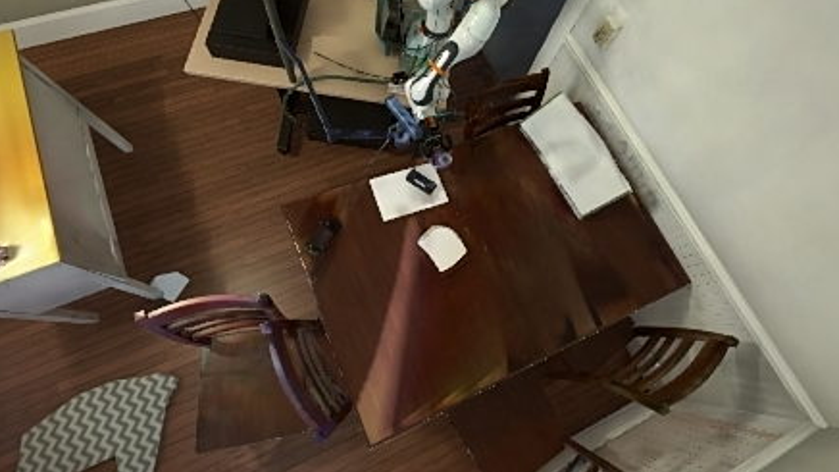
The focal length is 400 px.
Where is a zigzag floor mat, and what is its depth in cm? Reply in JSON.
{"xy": [131, 403], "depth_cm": 199.9}
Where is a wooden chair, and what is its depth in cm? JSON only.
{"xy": [480, 104], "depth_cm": 175.8}
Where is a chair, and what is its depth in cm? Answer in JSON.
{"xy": [522, 430], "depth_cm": 176.8}
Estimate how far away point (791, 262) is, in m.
1.343
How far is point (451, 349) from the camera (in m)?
1.548
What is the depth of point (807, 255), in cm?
128.9
